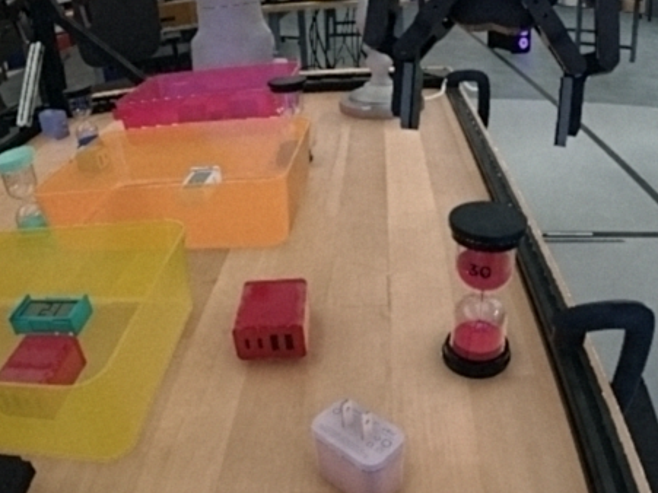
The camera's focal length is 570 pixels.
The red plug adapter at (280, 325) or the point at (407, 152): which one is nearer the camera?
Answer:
red plug adapter at (280, 325)
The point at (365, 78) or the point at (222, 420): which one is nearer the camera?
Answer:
point at (222, 420)
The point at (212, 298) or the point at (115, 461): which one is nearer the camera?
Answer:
point at (115, 461)
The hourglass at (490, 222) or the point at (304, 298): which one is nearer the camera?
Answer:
hourglass at (490, 222)
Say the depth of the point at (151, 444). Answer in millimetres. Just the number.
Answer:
313
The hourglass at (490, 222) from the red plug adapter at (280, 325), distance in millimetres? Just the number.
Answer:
144
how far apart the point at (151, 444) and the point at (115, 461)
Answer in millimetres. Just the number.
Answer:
24
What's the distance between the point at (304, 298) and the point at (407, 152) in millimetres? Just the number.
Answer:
359
